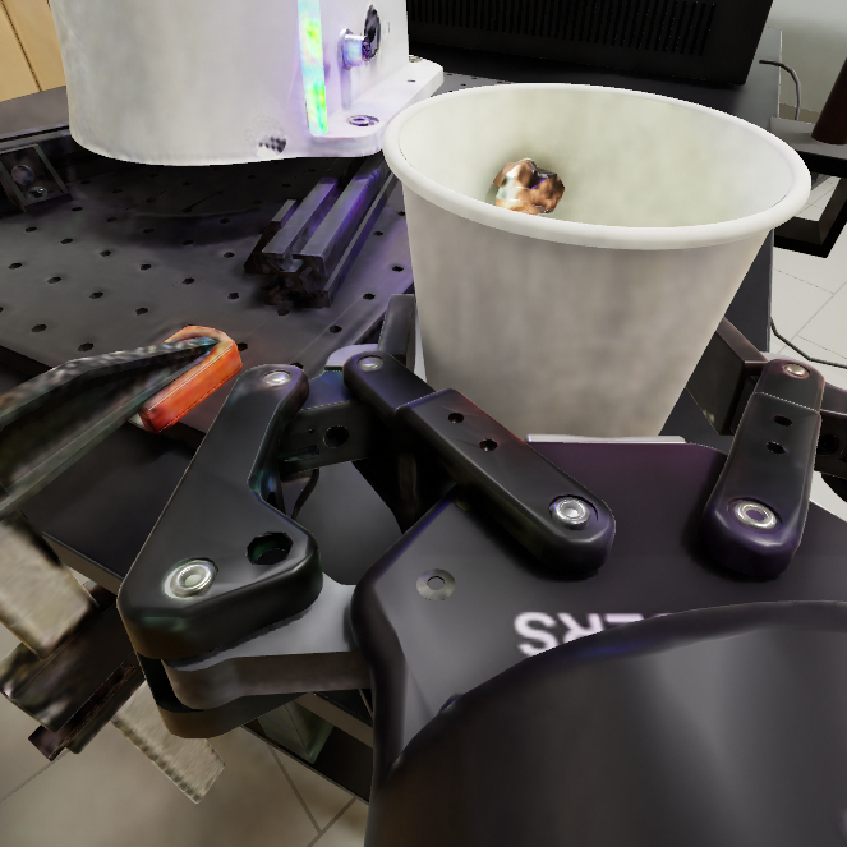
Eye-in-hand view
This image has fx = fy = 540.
Input: Is the gripper more to the left than pixel (358,277) is? Write 1 for yes and 0 for no.
Output: 0
Input: Are my finger tips less than 280 millimeters off from pixel (215,208)? Write 1 for yes and 0 for no.
Output: 1
Input: Depth reading at pixel (358,277)? Measure in millimetres.
Output: 246
